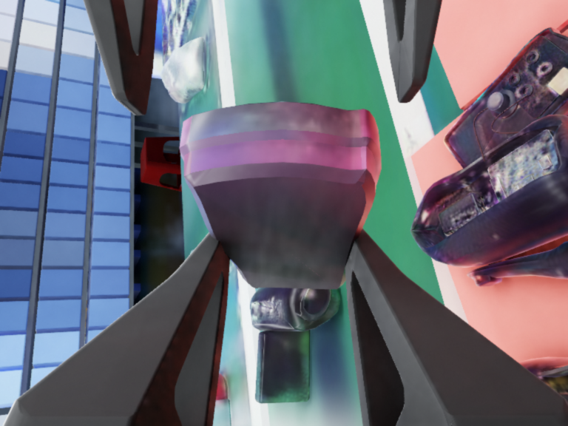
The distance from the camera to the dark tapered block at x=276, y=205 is 9.5 centimeters.
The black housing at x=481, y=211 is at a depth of 24.2 centimeters.
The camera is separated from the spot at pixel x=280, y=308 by 45.1 centimeters.
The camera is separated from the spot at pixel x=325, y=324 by 46.6 centimeters.
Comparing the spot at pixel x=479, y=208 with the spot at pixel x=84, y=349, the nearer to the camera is the spot at pixel x=84, y=349.
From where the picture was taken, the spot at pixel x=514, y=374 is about 6.6 centimeters away.
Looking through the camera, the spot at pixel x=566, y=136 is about 19.7 centimeters away.
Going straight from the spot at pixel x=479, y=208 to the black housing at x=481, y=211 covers 0.2 centimeters.
